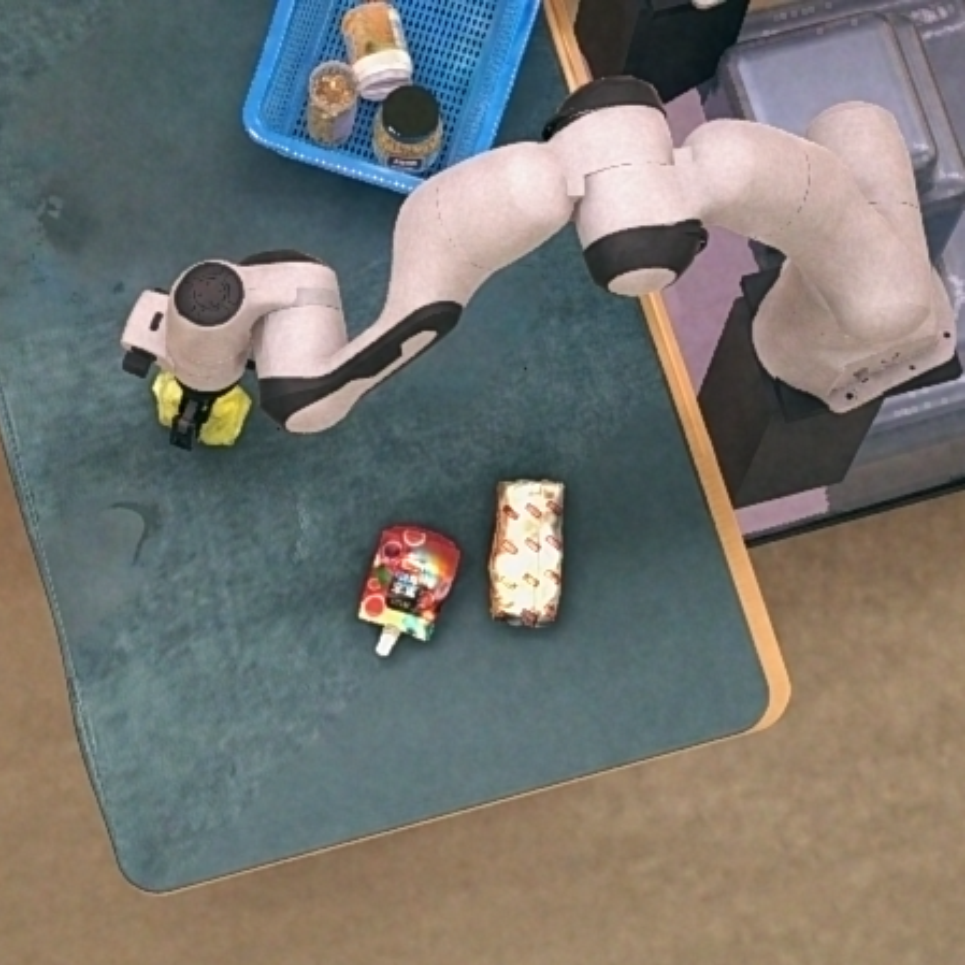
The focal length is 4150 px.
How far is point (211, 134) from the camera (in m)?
4.620
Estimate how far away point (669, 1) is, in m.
4.680
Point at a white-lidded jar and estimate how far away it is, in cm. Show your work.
Pixel: (359, 24)
Opposite edges: (344, 38), (401, 25)
Size in the image = sqrt((401 - 344)^2 + (38 - 25)^2) = 58 px
Real size: about 6.6 cm
Depth = focal length * real size / size in the image = 4150 * 6.6 / 58 = 472.2 cm
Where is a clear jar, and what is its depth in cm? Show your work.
Pixel: (329, 123)
Opposite edges: (307, 120), (352, 124)
Size in the image = sqrt((352 - 307)^2 + (124 - 120)^2) = 45 px
Real size: about 5.0 cm
Depth = focal length * real size / size in the image = 4150 * 5.0 / 45 = 461.1 cm
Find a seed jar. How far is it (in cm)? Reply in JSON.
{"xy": [411, 157], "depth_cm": 456.2}
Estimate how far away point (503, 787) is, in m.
4.418
